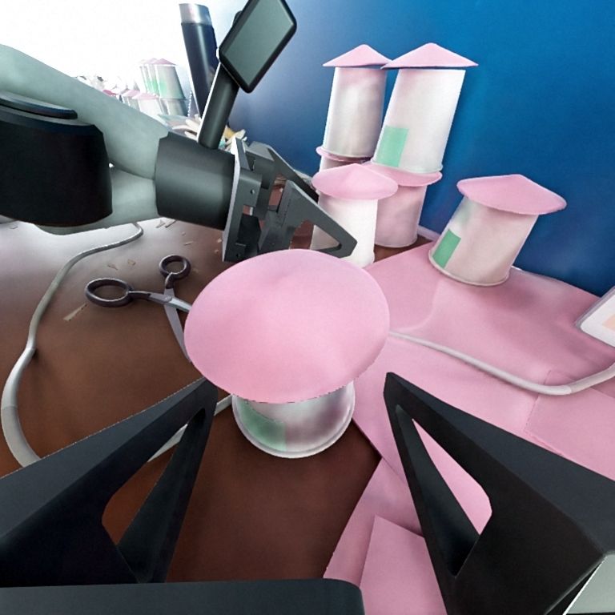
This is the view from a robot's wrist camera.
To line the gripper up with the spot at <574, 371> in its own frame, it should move 7 in right and 1 in down.
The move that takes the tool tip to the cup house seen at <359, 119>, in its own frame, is 2 in right, 6 in up and 8 in forward.
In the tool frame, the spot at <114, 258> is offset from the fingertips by 8 in left, 1 in up and 6 in forward.
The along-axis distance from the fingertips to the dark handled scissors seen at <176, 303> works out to 3 in.
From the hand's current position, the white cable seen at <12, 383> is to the left.
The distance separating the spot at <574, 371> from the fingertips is 7 in.
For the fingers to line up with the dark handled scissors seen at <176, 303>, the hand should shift 4 in left.
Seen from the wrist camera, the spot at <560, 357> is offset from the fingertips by 7 in right.
